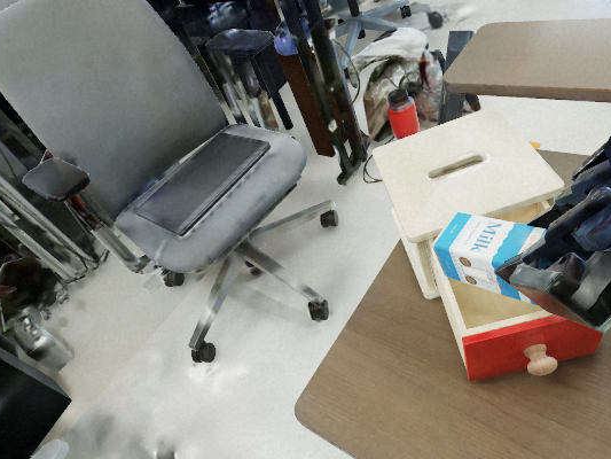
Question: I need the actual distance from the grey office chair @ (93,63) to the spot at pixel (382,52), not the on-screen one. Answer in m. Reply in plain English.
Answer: roughly 1.02 m

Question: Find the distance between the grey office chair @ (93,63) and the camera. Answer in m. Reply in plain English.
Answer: I'd say 1.19 m.

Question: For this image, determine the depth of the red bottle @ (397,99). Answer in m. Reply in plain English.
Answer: I'd say 1.56 m.

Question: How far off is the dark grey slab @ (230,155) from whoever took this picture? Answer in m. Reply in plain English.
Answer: The dark grey slab @ (230,155) sits about 1.27 m away.

